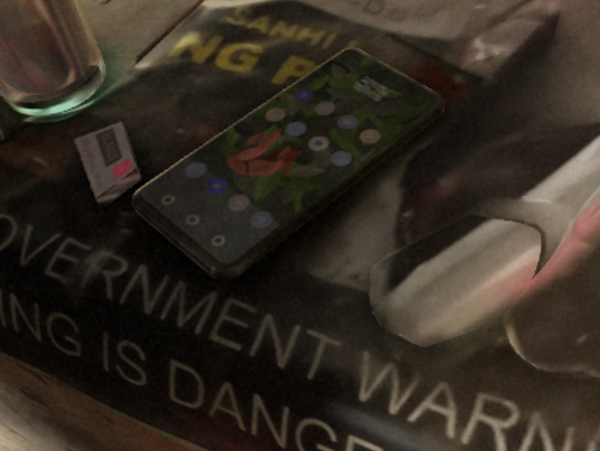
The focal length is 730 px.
(1) Work out how far the point at (254, 139) is from the tall glass at (33, 33).
Solution: 4.8 inches
(2) Work out how far the black mobile phone at (333, 134) is from the point at (237, 131).
Solution: 2.0 inches
(3) Work out how far the point at (450, 230) is from the point at (123, 171).
Solution: 6.7 inches
(4) Work out how far the point at (317, 188) is from the point at (406, 111).
Solution: 2.7 inches
(5) Give the depth of the black mobile phone at (333, 134) relative to the camera.
Solution: 15.3 inches
